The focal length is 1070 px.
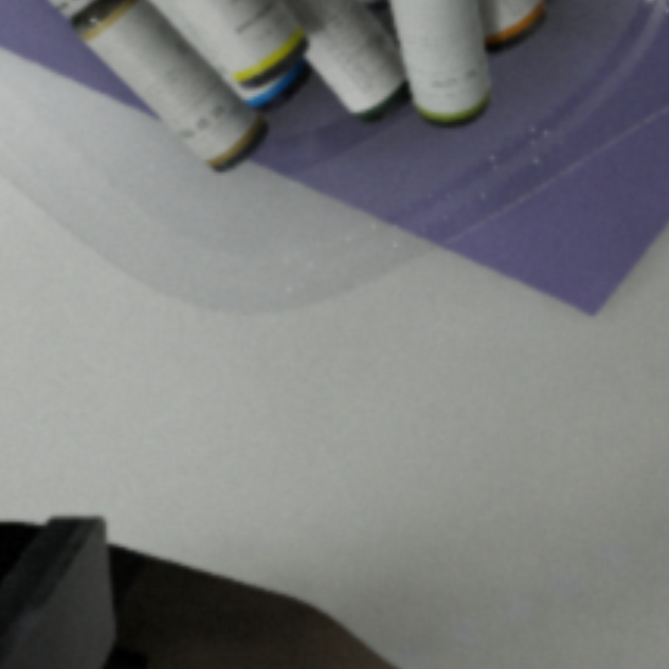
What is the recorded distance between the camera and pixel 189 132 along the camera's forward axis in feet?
1.070

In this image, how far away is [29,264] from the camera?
392 millimetres

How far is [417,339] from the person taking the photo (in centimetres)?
41.0

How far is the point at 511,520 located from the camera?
472mm

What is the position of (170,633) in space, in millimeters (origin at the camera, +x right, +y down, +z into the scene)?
(-237, 438, 1728)

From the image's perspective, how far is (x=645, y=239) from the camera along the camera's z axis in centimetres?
37.5

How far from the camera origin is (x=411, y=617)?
51.2 cm

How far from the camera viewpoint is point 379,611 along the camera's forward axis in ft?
1.671

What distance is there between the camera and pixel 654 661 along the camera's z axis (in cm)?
53.3

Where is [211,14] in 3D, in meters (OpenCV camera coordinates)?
(-0.033, -0.085, 0.281)

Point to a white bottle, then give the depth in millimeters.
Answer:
(439,82), 296 millimeters
